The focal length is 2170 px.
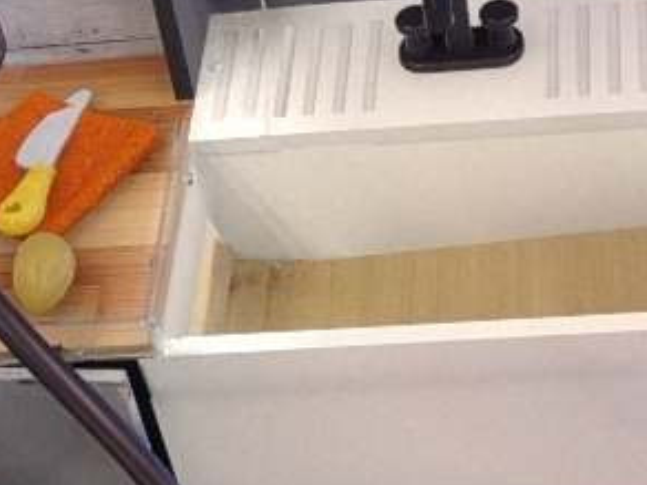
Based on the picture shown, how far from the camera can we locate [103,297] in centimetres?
118.8

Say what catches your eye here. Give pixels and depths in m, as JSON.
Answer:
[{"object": "cloth", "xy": [120, 147], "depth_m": 1.258}, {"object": "potato", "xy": [54, 271], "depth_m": 1.171}, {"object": "toy knife", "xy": [40, 160], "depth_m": 1.260}]

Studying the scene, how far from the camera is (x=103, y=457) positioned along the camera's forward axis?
120.1 centimetres

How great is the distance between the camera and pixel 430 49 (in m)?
1.28

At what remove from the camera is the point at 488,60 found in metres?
1.27

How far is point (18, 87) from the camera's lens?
133.2 cm

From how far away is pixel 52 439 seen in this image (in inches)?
47.17

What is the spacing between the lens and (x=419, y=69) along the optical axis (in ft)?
4.19

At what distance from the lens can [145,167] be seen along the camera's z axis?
49.61 inches
